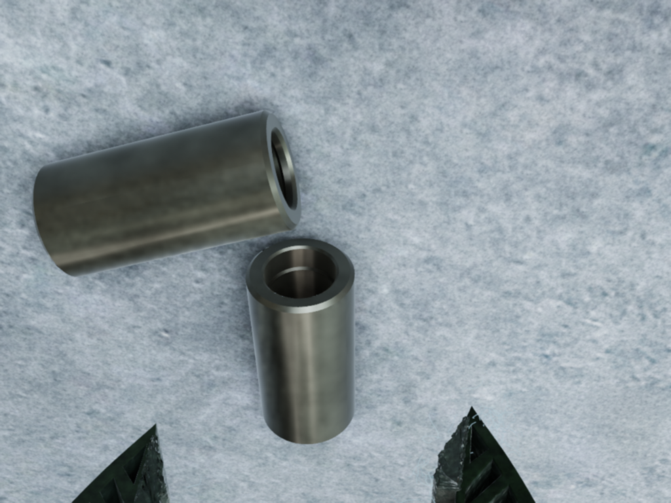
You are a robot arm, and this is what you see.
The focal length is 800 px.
Q1. The metal sleeve at (299, 318) or the point at (588, 371), which one's closer?
A1. metal sleeve at (299, 318)

Q2. closest to cam between the point at (549, 448) and the point at (403, 230)?
A2. point at (403, 230)

Q3. Can you tell if the point at (84, 306) is more than 0.2 m away from the camera? Answer yes or no.
A3. no

Q4. How far apart are the metal sleeve at (299, 318) and the point at (549, 448) in real space, point to point? Use meters. Roughly is fine.
A4. 0.08

Q5. Is distance camera to the point at (432, 386) smaller than 0.3 m? Answer yes or no.
A5. yes

Q6. So how far away from us is the point at (255, 372) in this picture? Use meters. Roughly is fine.
A6. 0.16

Q7. depth from camera for the point at (53, 312)
Use meters. Roughly is fine.
A7. 0.15

